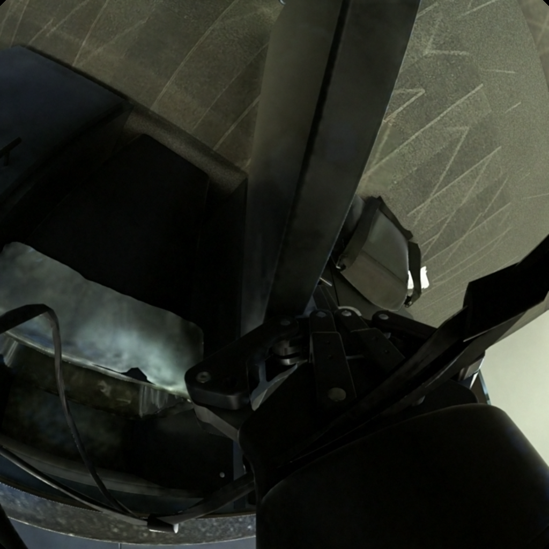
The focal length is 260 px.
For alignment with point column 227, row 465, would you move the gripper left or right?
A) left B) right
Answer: A
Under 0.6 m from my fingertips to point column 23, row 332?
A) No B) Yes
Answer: B
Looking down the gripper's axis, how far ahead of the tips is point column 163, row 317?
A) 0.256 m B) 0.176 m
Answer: B
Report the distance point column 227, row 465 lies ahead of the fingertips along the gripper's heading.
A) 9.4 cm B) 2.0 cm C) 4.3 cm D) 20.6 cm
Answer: C
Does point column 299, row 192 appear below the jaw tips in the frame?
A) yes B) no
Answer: B
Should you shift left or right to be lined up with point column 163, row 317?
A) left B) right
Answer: A
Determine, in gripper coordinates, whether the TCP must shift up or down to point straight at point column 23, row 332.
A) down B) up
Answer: A
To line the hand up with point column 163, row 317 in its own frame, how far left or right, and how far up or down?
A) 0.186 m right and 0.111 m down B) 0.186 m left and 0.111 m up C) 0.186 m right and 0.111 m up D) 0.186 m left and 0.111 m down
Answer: D
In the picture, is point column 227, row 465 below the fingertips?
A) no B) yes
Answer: B
